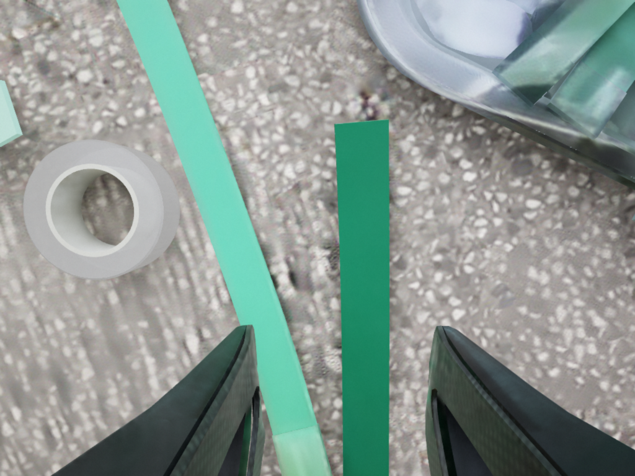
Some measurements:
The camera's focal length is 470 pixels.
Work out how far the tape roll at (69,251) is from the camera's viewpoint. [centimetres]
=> About 13.9 cm.
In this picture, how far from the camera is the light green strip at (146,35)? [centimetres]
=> About 15.0 cm.
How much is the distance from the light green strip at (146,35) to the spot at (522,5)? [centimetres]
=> About 11.7 cm.
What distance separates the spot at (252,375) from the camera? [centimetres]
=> About 8.4 cm.
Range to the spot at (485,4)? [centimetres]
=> About 13.7 cm.
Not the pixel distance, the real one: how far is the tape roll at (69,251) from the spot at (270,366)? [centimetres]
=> About 7.0 cm.
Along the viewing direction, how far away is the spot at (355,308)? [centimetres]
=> About 15.4 cm.
